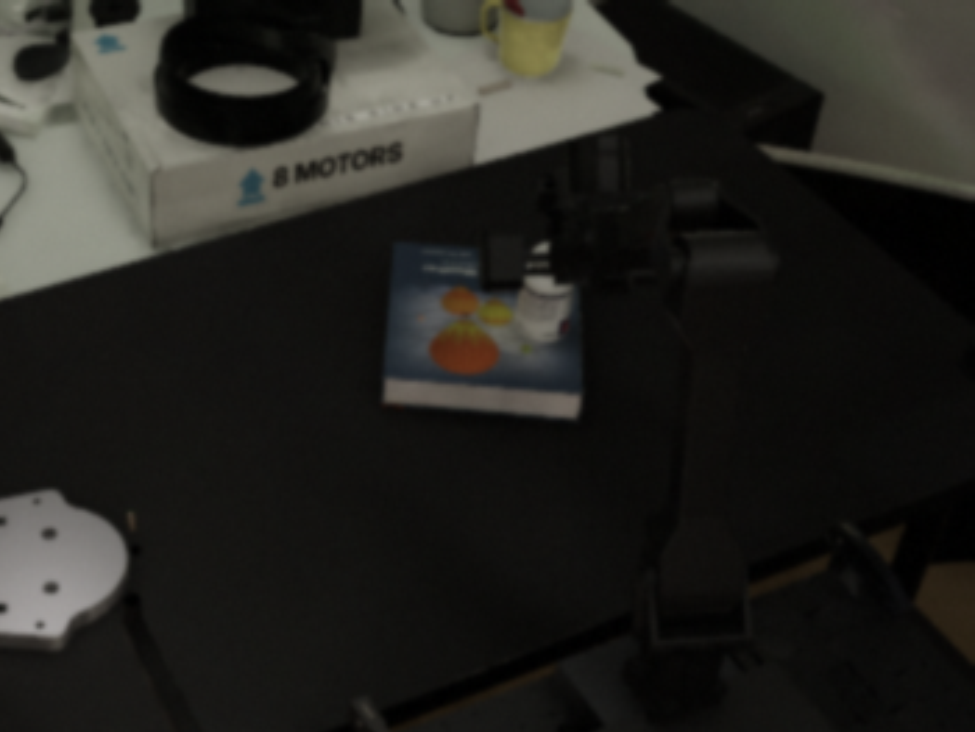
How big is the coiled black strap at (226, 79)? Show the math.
Real span ≈ 22.2 cm
Endpoints: (153, 79), (331, 79)
Span in the image = 331 - 153 = 178 px
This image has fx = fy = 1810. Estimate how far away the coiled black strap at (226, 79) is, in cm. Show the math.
Distance = focal length · real span / span in the image = 1810 · 22.2 / 178 = 225.7 cm
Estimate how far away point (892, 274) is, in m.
2.099
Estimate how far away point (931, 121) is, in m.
2.932
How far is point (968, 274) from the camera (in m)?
2.661
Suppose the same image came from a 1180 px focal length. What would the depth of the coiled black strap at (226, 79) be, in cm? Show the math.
Distance = focal length · real span / span in the image = 1180 · 22.2 / 178 = 147.2 cm
